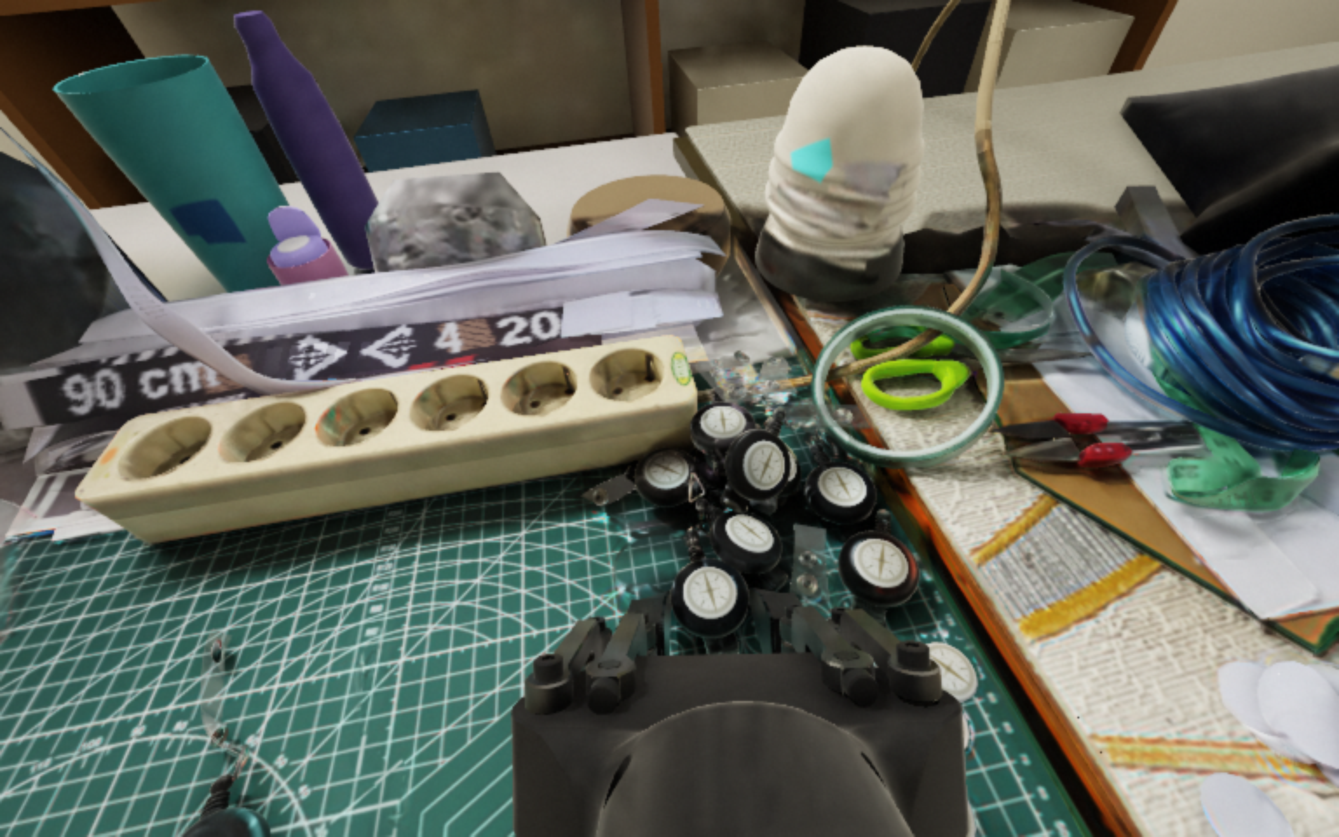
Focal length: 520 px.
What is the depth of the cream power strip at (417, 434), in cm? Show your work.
Physical size ≈ 28.4 cm
Endpoints: (75, 491), (695, 388)
Apparent size = √((695 - 75)² + (491 - 388)²) = 628 px
Distance from the camera = focal length · physical size / apparent size = 520 · 28.4 / 628 = 23.5 cm
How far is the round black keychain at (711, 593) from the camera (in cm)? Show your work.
Physical size ≈ 3.2 cm
Endpoints: (673, 585), (749, 601)
Apparent size = √((749 - 673)² + (601 - 585)²) = 78 px
Distance from the camera = focal length · physical size / apparent size = 520 · 3.2 / 78 = 21.3 cm
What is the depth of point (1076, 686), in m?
0.183
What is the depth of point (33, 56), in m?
0.842
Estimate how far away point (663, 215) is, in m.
0.356
